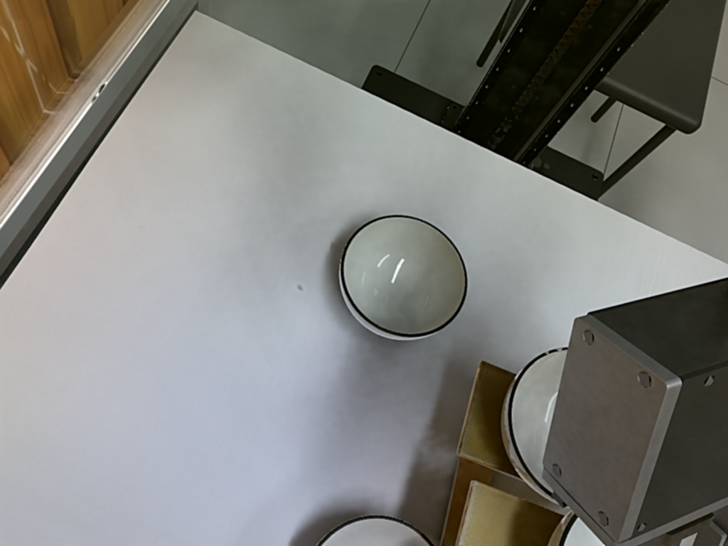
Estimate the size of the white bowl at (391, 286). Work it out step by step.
Real span ≈ 11.5 cm
Edge pixels: (339, 277), (467, 277)
Span in pixels = 467 - 339 = 128 px
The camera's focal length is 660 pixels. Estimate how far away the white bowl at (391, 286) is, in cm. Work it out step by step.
Distance from the camera = focal length · real span / span in pixels = 660 · 11.5 / 128 = 59.3 cm
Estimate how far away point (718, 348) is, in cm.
22.0
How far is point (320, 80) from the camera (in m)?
0.71
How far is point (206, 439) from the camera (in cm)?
54.7
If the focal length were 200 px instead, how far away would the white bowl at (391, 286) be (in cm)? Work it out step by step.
Distance from the camera = focal length · real span / span in pixels = 200 · 11.5 / 128 = 18.0 cm
